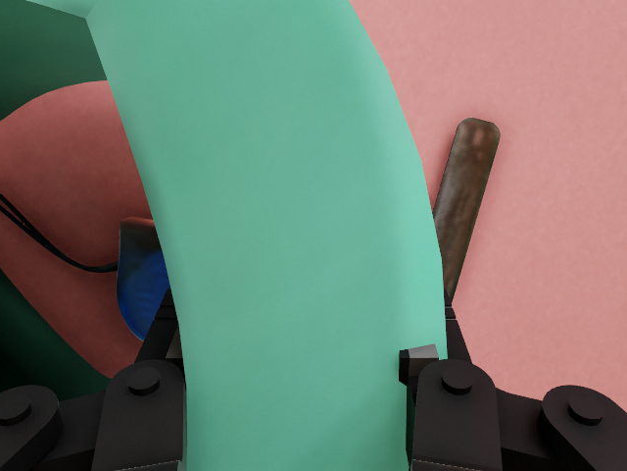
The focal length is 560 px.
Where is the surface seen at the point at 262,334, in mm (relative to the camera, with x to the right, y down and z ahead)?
(-8, 16, 92)

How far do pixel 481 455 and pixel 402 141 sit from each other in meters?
0.049

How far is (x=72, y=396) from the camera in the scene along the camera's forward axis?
0.249m

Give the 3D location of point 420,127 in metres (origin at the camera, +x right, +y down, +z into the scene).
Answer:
(0.053, -0.053, 0.277)

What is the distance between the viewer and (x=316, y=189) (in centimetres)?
9.1

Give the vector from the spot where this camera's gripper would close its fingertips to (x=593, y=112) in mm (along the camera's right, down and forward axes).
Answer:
(138, -76, 144)

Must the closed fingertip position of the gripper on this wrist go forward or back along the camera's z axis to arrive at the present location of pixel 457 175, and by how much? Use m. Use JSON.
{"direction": "forward", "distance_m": 0.146}

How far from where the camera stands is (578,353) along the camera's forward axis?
0.947 ft

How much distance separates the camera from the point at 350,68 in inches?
3.56

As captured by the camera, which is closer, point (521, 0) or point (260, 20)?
point (260, 20)

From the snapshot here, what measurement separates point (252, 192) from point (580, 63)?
24.0cm

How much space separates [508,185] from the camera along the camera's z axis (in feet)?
0.915

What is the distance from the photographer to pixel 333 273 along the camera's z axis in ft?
0.306

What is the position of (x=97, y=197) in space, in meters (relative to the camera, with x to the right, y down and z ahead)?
(-0.109, -0.019, 0.288)

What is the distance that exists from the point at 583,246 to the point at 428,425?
0.233 metres

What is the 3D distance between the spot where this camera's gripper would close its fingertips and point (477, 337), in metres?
0.186

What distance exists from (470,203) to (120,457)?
228mm

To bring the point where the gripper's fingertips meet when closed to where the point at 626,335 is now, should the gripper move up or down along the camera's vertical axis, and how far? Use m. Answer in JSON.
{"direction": "down", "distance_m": 0.035}

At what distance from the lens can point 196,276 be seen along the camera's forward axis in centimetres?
8.9

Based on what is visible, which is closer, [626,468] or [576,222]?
[626,468]

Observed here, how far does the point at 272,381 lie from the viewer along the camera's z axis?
9.3 centimetres

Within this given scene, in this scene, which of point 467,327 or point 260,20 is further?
point 467,327

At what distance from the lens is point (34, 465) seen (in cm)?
8.3

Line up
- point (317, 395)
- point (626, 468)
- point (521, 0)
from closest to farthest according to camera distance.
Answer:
point (626, 468) → point (317, 395) → point (521, 0)

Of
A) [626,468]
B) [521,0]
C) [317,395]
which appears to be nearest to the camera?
[626,468]

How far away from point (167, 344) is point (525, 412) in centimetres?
6.4

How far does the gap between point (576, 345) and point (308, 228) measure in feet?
0.807
